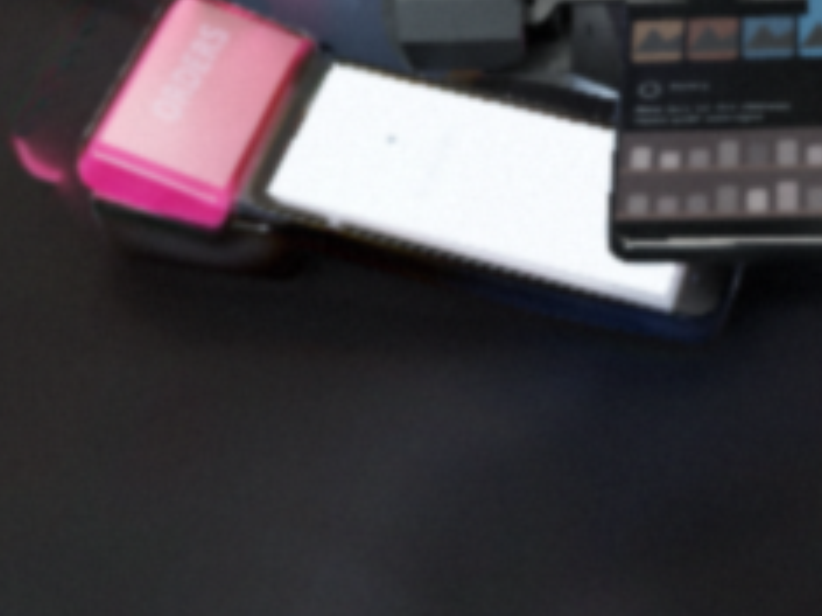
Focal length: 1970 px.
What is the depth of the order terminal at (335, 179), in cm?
67.2
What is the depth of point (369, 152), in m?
0.68
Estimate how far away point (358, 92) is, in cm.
69.9
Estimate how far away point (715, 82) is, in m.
0.62
